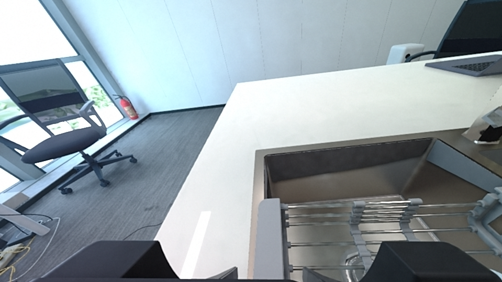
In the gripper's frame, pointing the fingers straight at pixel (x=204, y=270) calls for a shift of 8.2 centimeters to the left and 6.4 centimeters down.
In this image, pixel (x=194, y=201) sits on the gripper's left.
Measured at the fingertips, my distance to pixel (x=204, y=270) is 11.7 centimeters.
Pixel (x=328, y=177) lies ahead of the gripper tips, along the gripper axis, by 29.0 centimeters.
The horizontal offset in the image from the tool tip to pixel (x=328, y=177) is 15.6 centimeters to the right.
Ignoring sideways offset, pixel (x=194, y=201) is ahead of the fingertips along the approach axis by 15.2 centimeters.
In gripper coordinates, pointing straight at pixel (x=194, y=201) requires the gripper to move down.
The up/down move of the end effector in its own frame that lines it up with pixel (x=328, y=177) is 3.5 centimeters down.
